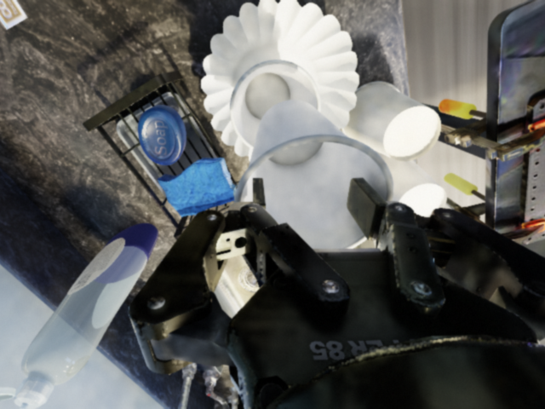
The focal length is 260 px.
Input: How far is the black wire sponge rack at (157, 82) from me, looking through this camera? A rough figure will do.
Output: 10 in
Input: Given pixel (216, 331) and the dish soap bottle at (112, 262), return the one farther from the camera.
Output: The dish soap bottle at (112, 262)
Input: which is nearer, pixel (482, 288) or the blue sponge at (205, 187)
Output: Pixel (482, 288)
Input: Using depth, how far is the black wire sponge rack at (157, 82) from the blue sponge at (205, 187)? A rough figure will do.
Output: 5 in
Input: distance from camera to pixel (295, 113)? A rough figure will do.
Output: 7 in
